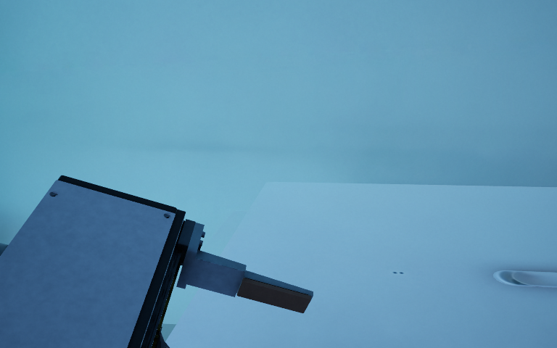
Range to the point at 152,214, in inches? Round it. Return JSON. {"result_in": 12}
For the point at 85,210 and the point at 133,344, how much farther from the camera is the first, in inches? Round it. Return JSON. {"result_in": 2}
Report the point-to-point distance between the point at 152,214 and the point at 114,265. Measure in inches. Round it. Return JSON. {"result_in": 2}
